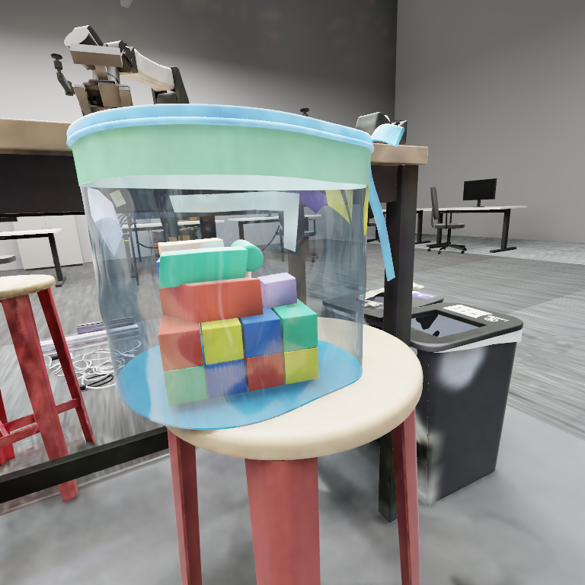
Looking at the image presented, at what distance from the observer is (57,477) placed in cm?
78.3

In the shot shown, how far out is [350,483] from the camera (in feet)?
3.622

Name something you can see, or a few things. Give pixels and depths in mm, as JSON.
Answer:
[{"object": "stool", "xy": [27, 329], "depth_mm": 984}, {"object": "clear bag", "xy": [186, 228], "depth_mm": 260}]

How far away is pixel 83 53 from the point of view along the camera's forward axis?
68.1 centimetres

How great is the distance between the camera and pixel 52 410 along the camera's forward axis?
41.07 inches

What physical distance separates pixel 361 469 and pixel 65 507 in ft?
3.121

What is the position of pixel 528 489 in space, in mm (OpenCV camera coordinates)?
(727, 608, 1050)

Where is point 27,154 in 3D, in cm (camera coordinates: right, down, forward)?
(-35.7, -18.6, 45.8)

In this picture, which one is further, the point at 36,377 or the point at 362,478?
the point at 362,478

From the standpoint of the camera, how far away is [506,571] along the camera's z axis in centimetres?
82.2

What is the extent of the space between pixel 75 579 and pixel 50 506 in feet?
1.016

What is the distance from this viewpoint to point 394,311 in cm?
82.3

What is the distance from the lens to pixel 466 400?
3.111 feet

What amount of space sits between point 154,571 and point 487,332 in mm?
1055

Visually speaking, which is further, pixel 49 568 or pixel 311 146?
pixel 49 568

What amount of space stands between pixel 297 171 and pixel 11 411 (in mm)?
1994

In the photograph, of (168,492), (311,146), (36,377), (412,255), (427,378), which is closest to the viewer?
(311,146)

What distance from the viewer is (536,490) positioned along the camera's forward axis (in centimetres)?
104.3
